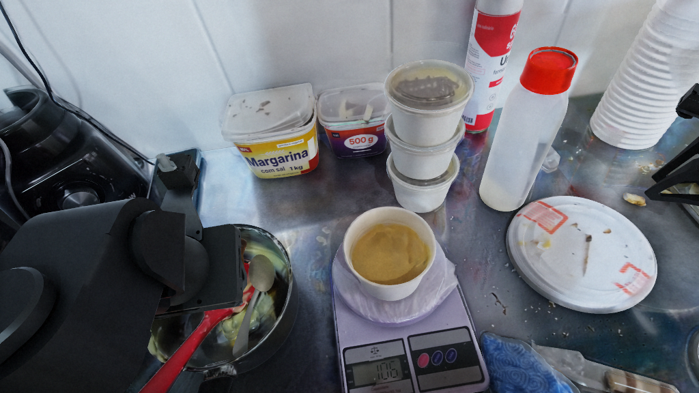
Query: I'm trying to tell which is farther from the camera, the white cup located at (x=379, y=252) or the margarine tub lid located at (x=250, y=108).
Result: the margarine tub lid
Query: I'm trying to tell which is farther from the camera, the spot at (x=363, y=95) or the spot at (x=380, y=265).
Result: the spot at (x=363, y=95)
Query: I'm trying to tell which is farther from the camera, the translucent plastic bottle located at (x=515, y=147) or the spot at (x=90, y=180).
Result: the spot at (x=90, y=180)
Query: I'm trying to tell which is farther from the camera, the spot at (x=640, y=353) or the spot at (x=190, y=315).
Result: the spot at (x=190, y=315)
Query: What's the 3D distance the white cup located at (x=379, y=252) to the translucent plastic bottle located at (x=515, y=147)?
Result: 0.21 m
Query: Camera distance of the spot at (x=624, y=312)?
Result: 0.40 m
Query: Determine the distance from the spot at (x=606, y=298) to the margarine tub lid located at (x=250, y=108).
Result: 0.55 m
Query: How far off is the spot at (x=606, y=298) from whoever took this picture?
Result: 0.40 m
